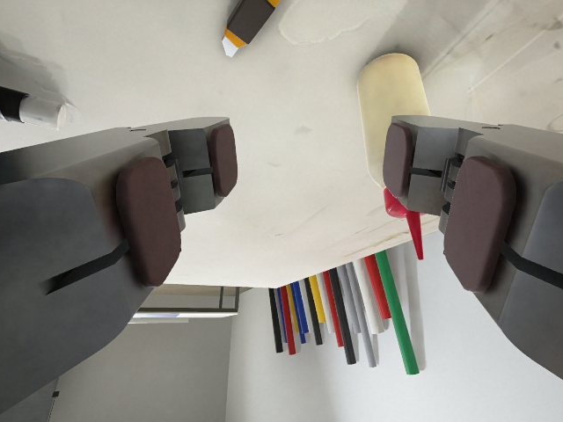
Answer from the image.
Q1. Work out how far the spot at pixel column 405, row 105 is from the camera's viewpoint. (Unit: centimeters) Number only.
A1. 19.6

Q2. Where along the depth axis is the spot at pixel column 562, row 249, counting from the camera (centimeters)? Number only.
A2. 4.3

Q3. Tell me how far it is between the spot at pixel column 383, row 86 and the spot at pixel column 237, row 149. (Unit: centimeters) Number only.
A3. 19.2

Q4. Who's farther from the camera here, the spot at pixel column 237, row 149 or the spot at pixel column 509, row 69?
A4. spot at pixel column 237, row 149

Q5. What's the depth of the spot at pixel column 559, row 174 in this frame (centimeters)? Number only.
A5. 4.2

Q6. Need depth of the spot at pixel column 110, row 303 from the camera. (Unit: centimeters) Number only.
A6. 5.9

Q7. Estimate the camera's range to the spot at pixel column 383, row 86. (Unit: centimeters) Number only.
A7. 20.8

